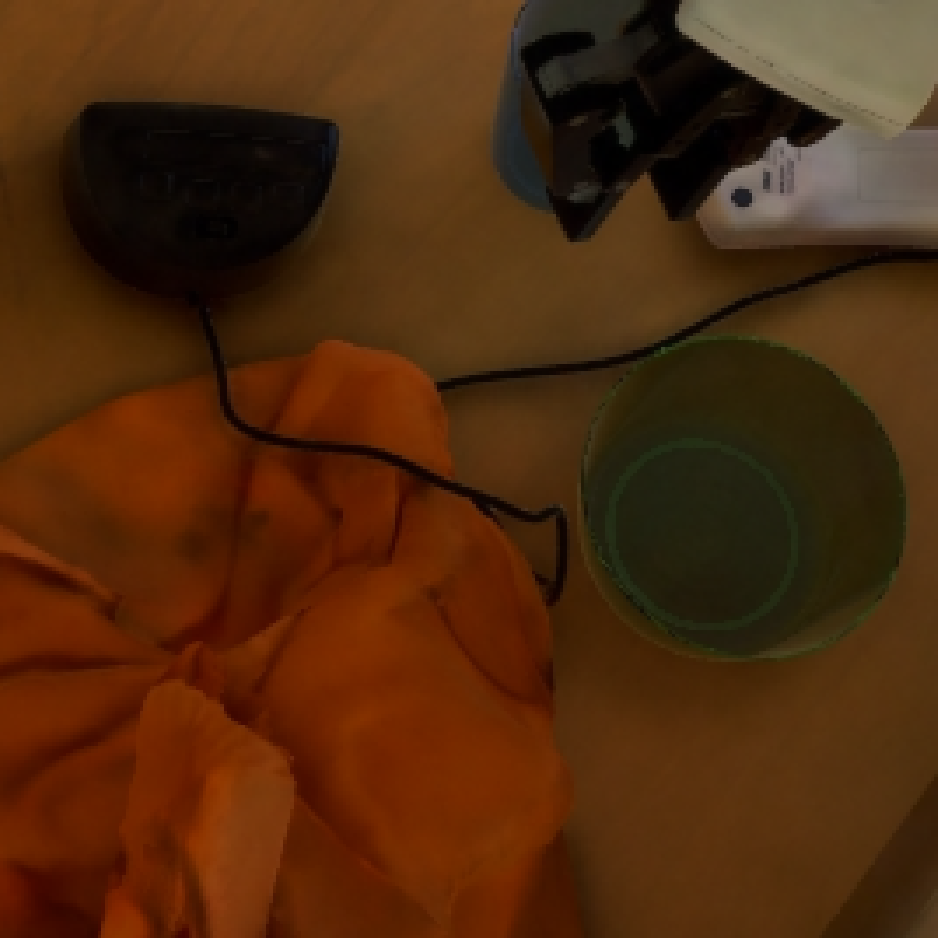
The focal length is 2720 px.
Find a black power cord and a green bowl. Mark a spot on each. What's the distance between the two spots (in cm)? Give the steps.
Black power cord: at (218, 362), depth ≈ 99.5 cm
Green bowl: at (764, 463), depth ≈ 101.7 cm
Difference across the image ≈ 20.8 cm
Depth difference = 101.7 - 99.5 = 2.2 cm
Straight-line distance = sqrt(difference across the image^2 + depth difference^2) = sqrt(20.8^2 + 2.2^2) = 20.9 cm
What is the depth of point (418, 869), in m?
0.78
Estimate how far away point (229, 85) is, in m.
1.05
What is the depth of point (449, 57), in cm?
107.0
